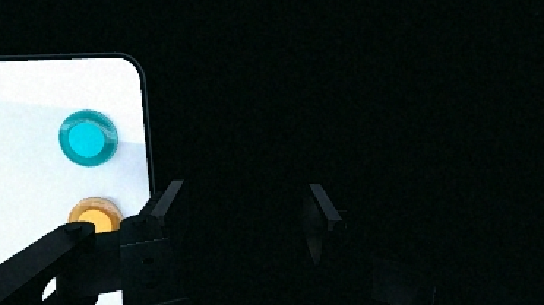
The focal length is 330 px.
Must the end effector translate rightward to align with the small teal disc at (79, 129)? nope
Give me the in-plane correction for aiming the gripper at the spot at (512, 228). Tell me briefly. Just 14.9 cm to the right and 2.9 cm down.
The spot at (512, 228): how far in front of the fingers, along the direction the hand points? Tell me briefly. Close to 3.5 cm.
